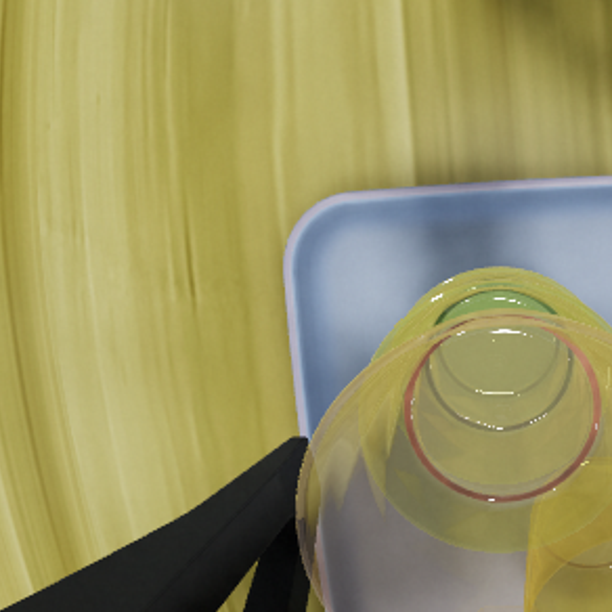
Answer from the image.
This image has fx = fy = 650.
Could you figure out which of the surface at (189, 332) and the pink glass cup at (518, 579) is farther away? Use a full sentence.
Of the surface at (189, 332) and the pink glass cup at (518, 579), the one sitting further away is the surface at (189, 332).
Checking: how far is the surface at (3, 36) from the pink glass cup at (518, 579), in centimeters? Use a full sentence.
A straight line from the surface at (3, 36) to the pink glass cup at (518, 579) would be 37.0 centimeters long.
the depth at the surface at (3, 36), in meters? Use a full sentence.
The depth of the surface at (3, 36) is 0.332 meters.
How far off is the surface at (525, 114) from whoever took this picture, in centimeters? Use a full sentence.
The estimated depth of the surface at (525, 114) from the camera is 25.9 centimeters.
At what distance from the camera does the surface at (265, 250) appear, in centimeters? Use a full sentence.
The camera is separated from the surface at (265, 250) by 29.9 centimeters.
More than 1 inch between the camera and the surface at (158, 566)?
yes
